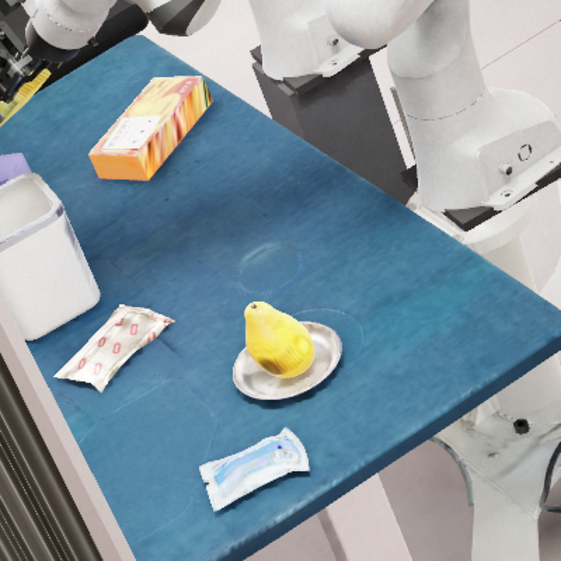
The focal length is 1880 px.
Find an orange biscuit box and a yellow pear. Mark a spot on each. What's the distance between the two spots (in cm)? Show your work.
Orange biscuit box: at (142, 139), depth ≈ 281.7 cm
Yellow pear: at (269, 330), depth ≈ 228.7 cm
Offset in the image plane ≈ 30.9 cm
Depth offset = 281.7 - 228.7 = 53.0 cm
Straight-line distance = √(offset in the image plane² + depth offset²) = √(30.9² + 53.0²) = 61.3 cm
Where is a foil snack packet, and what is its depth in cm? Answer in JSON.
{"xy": [121, 330], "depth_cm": 251.2}
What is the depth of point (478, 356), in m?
2.233
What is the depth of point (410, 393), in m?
2.228
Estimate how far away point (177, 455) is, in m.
2.297
